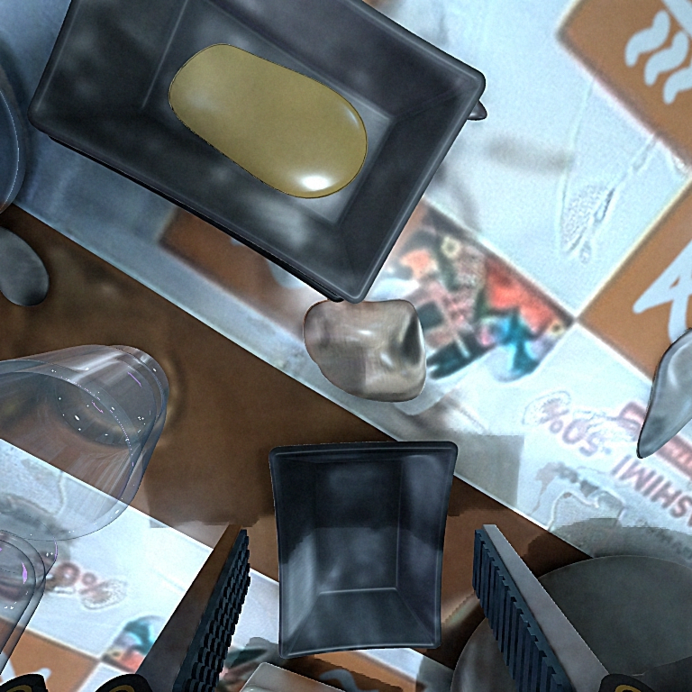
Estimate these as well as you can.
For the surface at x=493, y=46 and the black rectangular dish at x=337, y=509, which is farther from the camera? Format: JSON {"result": "black rectangular dish at x=337, y=509"}
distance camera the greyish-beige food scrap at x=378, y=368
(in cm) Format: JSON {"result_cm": 15.6}
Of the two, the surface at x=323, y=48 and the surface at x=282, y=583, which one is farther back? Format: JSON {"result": "surface at x=282, y=583"}
